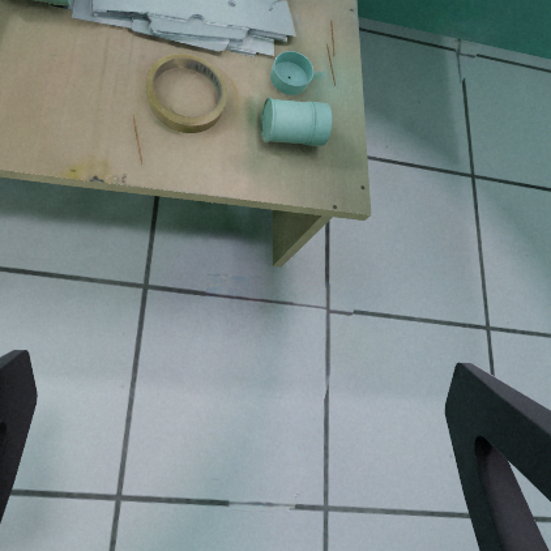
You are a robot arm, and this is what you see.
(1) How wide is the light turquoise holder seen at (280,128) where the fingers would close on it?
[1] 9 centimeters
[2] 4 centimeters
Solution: 2
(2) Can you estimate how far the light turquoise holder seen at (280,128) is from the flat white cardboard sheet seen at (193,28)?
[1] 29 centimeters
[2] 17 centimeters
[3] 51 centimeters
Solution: 2
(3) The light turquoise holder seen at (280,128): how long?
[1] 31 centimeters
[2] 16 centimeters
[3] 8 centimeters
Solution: 3
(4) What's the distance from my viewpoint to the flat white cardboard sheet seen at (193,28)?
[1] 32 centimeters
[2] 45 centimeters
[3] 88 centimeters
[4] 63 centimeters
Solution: 4
